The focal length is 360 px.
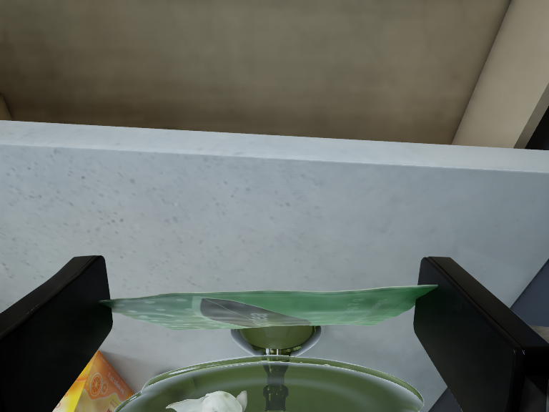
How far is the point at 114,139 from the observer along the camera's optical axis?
302 mm

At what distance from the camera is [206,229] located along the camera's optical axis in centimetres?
34.6

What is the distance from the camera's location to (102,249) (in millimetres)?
364

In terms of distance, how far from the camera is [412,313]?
0.431 m

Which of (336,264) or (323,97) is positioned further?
(323,97)

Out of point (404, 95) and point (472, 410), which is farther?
point (404, 95)

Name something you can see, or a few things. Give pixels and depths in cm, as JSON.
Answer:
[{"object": "mint tea sachet", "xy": [206, 306], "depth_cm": 9.4}]

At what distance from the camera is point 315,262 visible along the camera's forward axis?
37.4 cm

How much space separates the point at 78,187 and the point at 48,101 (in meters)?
0.223

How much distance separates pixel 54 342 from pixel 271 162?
0.787 feet

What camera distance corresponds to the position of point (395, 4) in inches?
15.42

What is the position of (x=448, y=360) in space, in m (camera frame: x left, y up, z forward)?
(-0.036, -0.032, 0.076)

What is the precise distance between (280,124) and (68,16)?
0.881 ft

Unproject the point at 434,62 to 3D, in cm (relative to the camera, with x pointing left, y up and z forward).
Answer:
(-19.0, 17.0, 43.0)

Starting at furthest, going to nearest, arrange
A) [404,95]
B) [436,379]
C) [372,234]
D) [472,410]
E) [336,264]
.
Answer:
[436,379]
[404,95]
[336,264]
[372,234]
[472,410]

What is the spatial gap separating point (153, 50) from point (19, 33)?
0.490ft

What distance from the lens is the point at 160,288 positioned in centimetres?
40.3

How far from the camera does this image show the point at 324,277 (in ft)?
1.277
